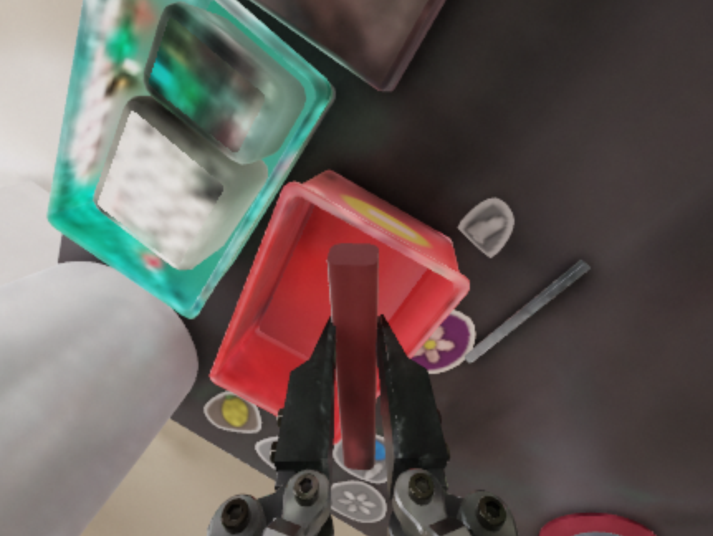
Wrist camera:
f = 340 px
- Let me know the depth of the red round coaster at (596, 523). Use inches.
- Depth: 10.8 in.
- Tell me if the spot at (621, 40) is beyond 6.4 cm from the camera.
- Yes
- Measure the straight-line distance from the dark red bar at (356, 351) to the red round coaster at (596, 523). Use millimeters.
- Estimated: 305 mm.
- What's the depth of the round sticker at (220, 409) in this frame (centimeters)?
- Looks like 30.8 cm.
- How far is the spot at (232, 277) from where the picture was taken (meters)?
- Approximately 0.239 m.
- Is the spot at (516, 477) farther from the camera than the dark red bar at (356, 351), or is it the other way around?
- the spot at (516, 477)
